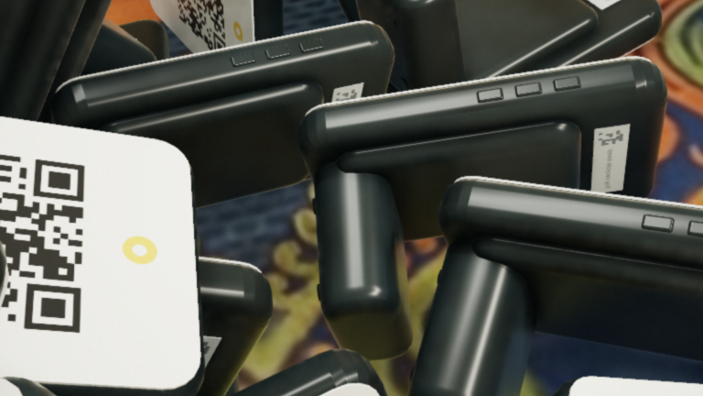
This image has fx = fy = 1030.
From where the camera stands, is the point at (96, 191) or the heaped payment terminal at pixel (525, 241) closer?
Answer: The point at (96, 191)
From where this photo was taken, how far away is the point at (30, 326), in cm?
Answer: Approx. 28.8cm
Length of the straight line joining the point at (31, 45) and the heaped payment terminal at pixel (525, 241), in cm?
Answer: Approx. 20.5cm
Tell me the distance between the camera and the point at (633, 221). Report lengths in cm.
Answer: Approx. 35.7cm
